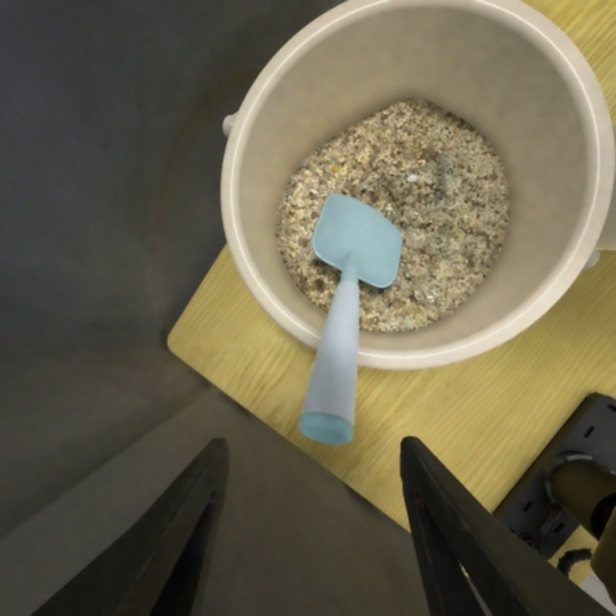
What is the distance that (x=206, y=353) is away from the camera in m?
0.37

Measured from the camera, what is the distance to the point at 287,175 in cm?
24.3

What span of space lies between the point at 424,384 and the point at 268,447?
20.9 centimetres

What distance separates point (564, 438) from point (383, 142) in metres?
0.37

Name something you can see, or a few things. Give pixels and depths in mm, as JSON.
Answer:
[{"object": "light blue utensil", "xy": [342, 227], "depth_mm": 221}]

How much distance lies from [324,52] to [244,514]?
0.35 metres

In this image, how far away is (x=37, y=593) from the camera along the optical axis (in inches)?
4.88

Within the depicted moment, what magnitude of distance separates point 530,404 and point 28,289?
1.654 ft

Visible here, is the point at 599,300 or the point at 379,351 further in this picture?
the point at 599,300

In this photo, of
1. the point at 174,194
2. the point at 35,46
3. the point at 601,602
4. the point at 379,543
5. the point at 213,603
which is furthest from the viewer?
the point at 601,602

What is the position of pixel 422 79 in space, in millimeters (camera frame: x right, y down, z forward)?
(85, -170, 198)

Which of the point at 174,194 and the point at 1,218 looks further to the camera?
the point at 174,194

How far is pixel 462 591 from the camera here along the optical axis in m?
0.07

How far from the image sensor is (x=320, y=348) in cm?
14.1

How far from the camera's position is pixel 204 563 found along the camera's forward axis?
73mm

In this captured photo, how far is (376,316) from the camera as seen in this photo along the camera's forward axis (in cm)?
21.2

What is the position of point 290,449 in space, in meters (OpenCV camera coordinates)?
(-0.023, 0.187, 0.349)

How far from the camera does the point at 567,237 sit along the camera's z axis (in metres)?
0.15
